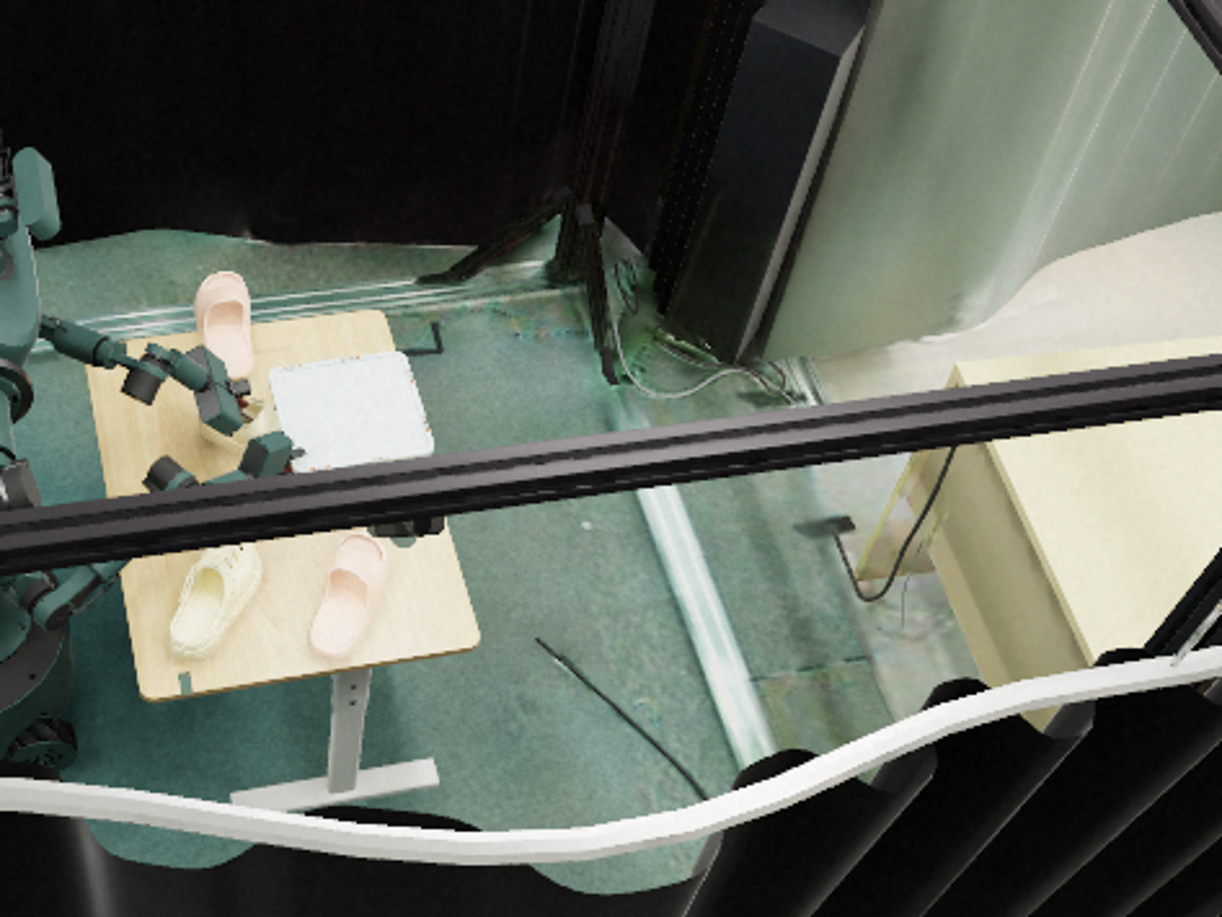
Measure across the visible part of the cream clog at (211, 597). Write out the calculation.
Real size ≈ 11.0 cm
Edges: (186, 580), (237, 615)
Size in the image = √((237 − 186)² + (615 − 580)²) = 62 px
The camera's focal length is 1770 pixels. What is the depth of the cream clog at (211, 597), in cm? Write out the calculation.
Depth = focal length × real size ÷ size in the image = 1770 × 11.0 ÷ 62 = 314.0 cm
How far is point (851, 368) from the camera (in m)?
4.42
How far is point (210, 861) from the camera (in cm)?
353.3
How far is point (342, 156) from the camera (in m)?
4.30
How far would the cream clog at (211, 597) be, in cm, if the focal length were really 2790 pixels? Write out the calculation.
Depth = focal length × real size ÷ size in the image = 2790 × 11.0 ÷ 62 = 495.0 cm
